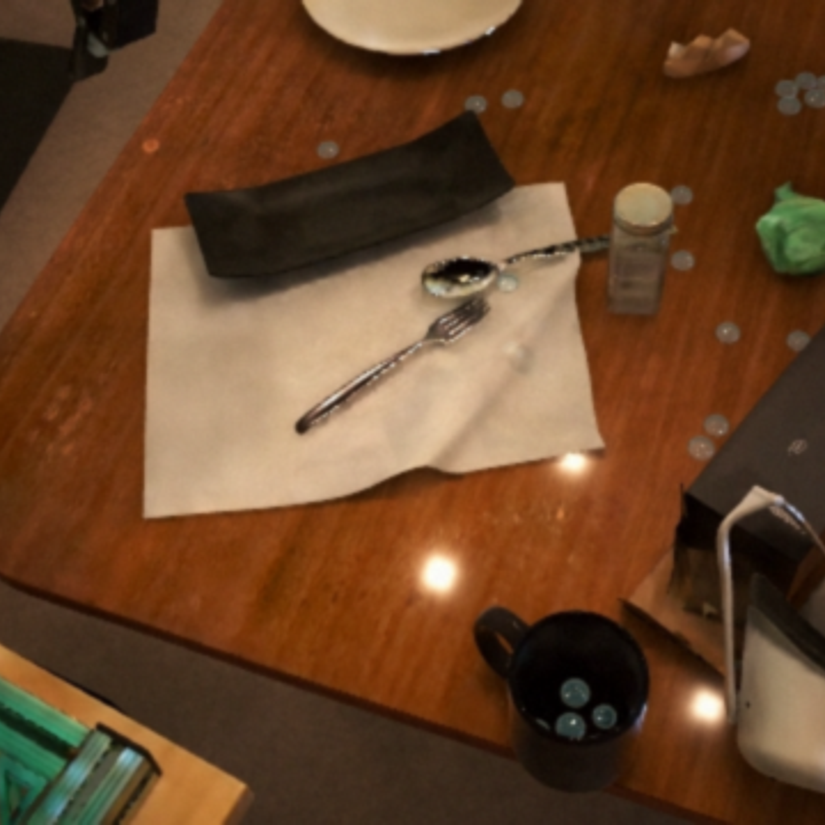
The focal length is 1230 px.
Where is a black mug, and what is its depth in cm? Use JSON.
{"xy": [560, 642], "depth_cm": 76.1}
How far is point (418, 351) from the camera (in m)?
0.96
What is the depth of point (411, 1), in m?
1.18
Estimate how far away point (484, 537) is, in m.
0.87
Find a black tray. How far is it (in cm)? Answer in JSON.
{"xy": [335, 198], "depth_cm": 104.1}
